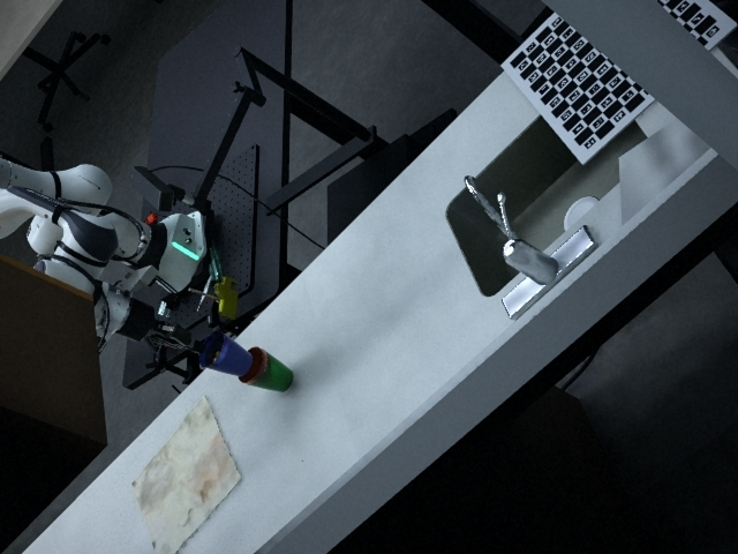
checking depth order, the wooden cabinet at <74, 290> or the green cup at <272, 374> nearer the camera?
The wooden cabinet.

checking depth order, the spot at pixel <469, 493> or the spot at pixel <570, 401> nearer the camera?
The spot at pixel <469, 493>.

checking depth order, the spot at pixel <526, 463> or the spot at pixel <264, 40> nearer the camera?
The spot at pixel <526, 463>.

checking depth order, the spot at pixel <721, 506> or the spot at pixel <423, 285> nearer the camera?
The spot at pixel <423, 285>.

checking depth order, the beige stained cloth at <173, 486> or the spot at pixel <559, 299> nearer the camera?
The spot at pixel <559, 299>.

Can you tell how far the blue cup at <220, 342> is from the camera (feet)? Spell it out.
Eight feet.

